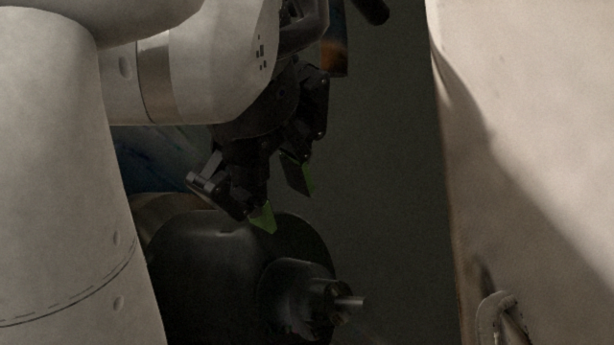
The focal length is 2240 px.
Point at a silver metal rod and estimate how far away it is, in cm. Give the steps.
Pixel: (348, 301)
Opposite edges: (333, 304), (371, 304)
Size in the image = 371 - 333 = 38 px
Actual size: about 3.5 cm
Depth = focal length * actual size / size in the image = 2240 * 3.5 / 38 = 206.3 cm
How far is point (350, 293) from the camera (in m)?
2.018
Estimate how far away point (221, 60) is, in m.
1.405
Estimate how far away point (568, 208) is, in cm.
138.2
